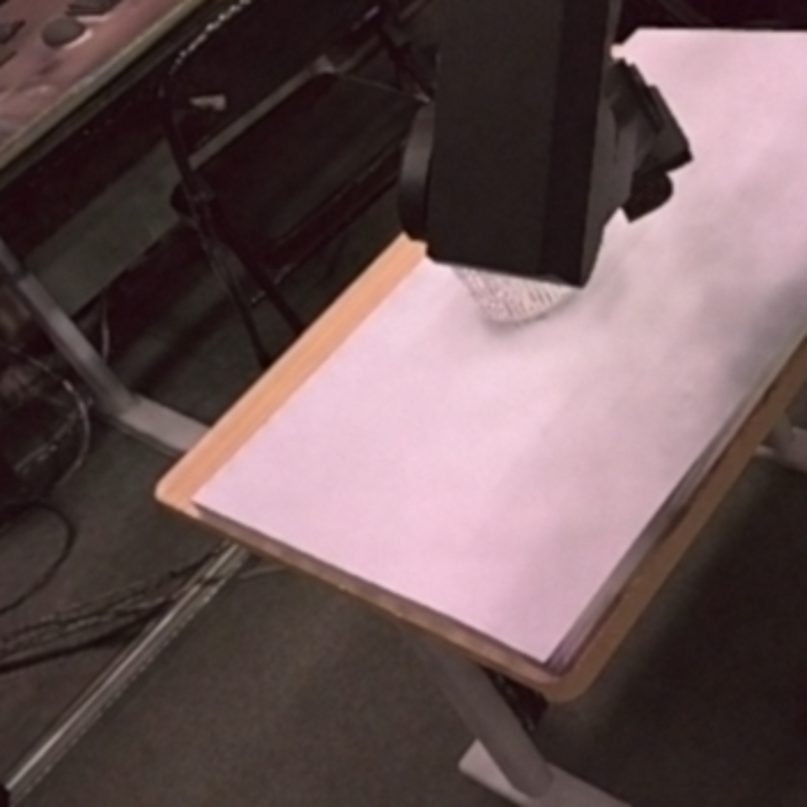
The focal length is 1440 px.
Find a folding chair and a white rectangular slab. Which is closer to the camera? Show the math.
Folding chair: pixel (306, 205), depth ≈ 229.5 cm
White rectangular slab: pixel (444, 444), depth ≈ 132.3 cm
Depths: 132.3 < 229.5
Closer to the camera: white rectangular slab
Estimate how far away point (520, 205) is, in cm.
76.5
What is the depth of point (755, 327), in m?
1.27
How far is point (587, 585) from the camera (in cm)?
111.3
